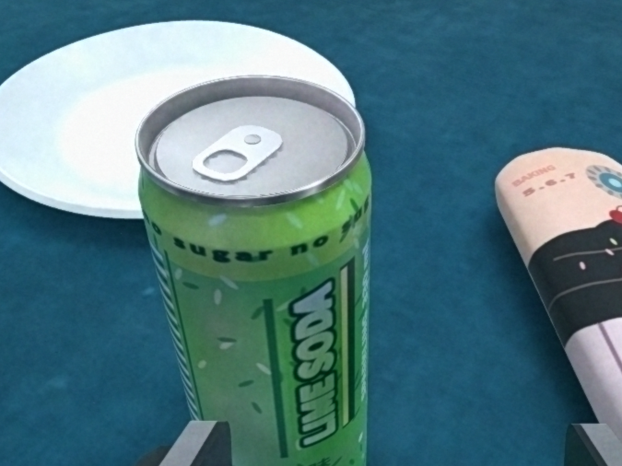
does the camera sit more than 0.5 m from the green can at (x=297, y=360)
No.
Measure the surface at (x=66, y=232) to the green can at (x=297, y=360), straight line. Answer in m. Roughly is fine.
0.23 m.
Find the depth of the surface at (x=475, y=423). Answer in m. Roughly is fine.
0.30 m.
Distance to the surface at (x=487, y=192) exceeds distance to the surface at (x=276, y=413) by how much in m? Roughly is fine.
0.20 m.
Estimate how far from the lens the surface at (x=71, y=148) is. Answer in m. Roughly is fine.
0.45 m.
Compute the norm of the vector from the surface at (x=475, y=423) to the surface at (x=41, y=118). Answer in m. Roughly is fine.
0.31 m.
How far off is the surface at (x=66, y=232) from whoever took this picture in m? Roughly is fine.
0.40 m.
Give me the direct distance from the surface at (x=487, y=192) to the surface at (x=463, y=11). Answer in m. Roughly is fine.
0.22 m.
